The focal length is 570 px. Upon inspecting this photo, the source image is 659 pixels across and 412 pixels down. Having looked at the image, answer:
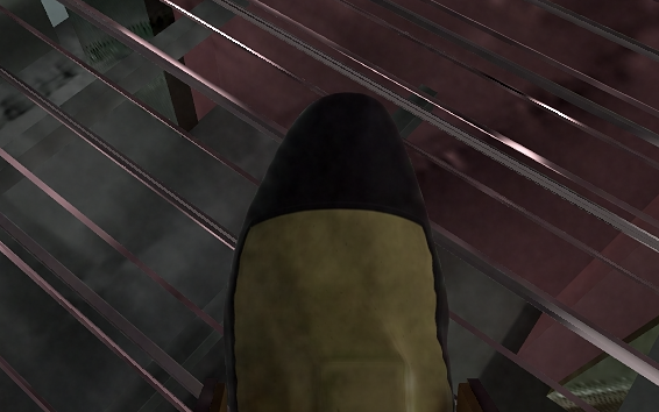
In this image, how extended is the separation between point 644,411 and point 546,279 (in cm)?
54.2

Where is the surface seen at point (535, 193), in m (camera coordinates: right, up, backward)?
(0.295, 0.017, -0.837)

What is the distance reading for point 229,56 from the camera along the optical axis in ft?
3.587

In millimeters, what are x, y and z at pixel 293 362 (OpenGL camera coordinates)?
(-11, -46, -167)

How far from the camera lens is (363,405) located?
140 mm

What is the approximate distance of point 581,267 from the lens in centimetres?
88.3

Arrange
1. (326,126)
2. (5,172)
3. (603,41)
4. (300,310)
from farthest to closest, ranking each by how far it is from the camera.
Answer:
(603,41) → (5,172) → (326,126) → (300,310)

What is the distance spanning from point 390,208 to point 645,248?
0.487 m

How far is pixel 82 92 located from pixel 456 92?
1.580ft

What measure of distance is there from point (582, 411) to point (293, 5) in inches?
30.15

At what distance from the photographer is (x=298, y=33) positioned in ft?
3.014

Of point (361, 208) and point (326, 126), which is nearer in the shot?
point (361, 208)

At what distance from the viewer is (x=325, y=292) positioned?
197mm

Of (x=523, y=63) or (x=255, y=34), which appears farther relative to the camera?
(x=255, y=34)

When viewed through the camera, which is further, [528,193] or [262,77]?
[262,77]

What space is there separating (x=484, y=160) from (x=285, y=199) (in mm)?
666

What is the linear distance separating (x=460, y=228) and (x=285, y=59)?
422 millimetres

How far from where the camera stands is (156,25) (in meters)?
0.937

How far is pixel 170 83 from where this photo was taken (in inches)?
41.22

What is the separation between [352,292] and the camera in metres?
0.198

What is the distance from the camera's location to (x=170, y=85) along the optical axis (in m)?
1.051

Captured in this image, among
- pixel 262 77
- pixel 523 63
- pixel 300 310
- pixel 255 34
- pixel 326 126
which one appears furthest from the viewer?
pixel 262 77

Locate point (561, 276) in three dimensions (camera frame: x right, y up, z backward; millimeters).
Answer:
(370, -113, -928)
